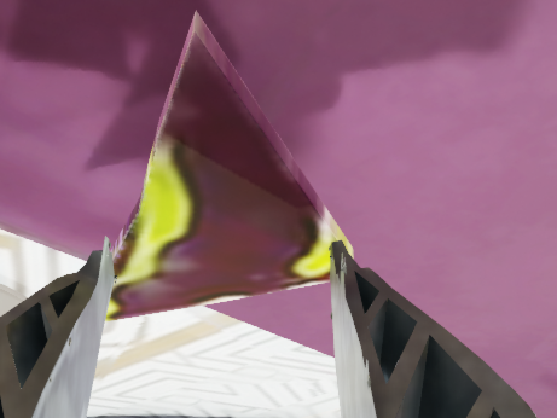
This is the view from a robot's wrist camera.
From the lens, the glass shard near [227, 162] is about 10.5 cm away.
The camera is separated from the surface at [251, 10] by 13.1 cm.
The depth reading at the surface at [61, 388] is 9.6 cm.
